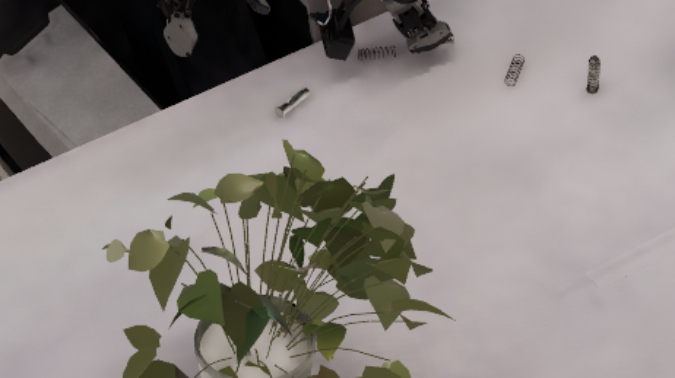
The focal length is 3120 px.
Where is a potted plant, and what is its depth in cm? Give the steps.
Location: (254, 330)
Opposite edges: (194, 338), (410, 224)
Size in pixels = √((410 − 194)² + (338 − 224)²) = 244 px
Actual size ≈ 29.1 cm
Depth = focal length × actual size / size in pixels = 3120 × 29.1 / 244 = 372.1 cm
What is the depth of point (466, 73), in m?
4.216
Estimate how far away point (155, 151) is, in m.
4.071
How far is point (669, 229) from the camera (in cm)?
400.1
